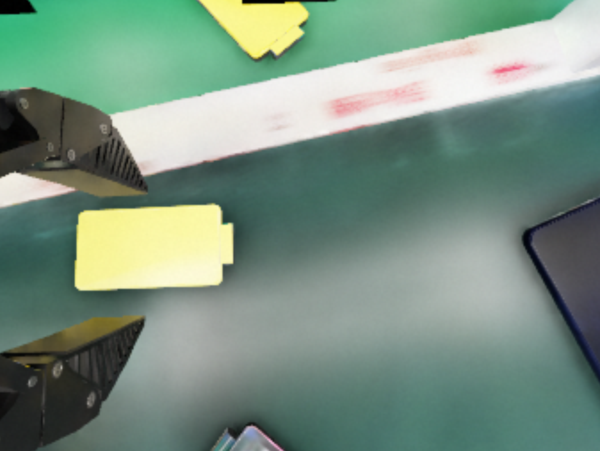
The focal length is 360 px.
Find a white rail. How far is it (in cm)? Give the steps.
Position in the image: (486, 56)
Edge pixels: (367, 59), (381, 122)
Span in pixels = √((381 − 367)² + (122 − 59)²) = 65 px
Real span ≈ 4.5 cm
Distance from the camera = focal length × real span / span in pixels = 360 × 4.5 / 65 = 24.9 cm
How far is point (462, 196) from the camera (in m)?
0.23
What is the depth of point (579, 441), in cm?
20.6
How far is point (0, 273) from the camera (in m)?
0.24
